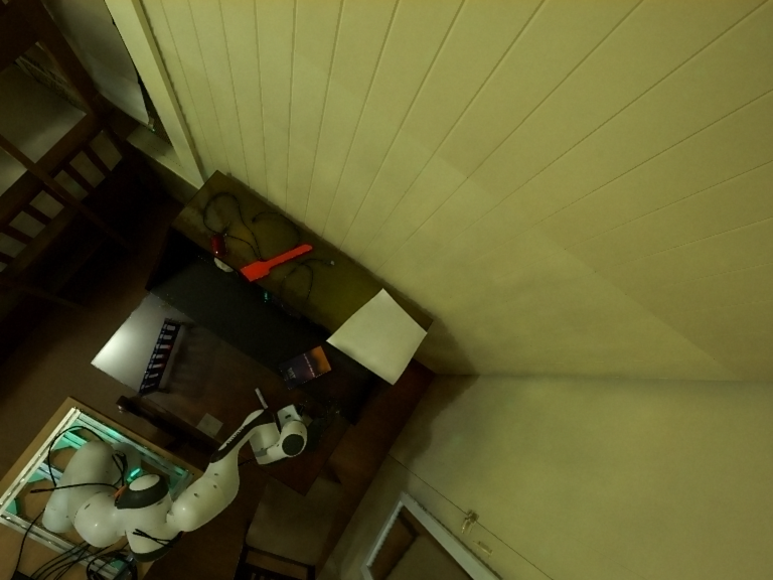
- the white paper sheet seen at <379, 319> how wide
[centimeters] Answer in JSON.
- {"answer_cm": 28}
